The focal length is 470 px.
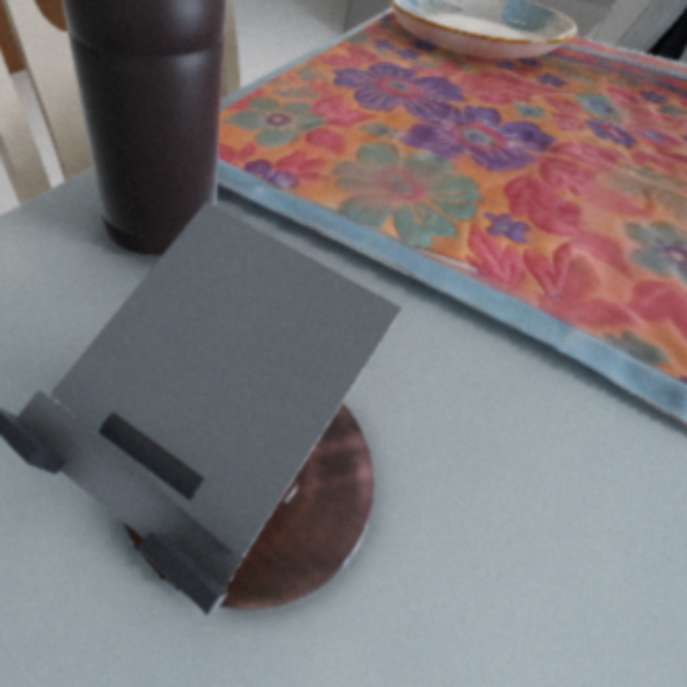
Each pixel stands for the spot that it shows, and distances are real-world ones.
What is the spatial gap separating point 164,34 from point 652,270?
294 millimetres

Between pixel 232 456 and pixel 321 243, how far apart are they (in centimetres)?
18.0

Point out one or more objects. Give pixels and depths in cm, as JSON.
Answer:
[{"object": "phone stand", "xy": [263, 342], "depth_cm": 12.9}, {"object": "dark flask", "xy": [135, 143], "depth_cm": 17.8}, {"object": "white round plate", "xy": [435, 7], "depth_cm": 59.2}]

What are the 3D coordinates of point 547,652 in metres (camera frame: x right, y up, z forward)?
(0.055, -0.093, 0.177)

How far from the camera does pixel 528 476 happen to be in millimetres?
216

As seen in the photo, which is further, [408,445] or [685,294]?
[685,294]

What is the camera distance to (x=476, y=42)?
0.48m

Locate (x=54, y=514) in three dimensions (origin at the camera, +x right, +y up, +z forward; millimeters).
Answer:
(-105, -58, 150)

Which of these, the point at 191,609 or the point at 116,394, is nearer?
the point at 116,394

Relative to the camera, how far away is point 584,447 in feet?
0.76

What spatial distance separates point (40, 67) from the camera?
0.38 meters

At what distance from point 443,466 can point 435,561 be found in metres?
0.04

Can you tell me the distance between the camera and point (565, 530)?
20.6 cm

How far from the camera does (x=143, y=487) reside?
11.7 centimetres

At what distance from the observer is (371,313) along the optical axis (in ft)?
0.44

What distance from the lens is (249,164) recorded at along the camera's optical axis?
29.7 cm

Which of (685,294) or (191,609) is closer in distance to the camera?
(191,609)

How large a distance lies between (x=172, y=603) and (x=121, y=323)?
9.0cm
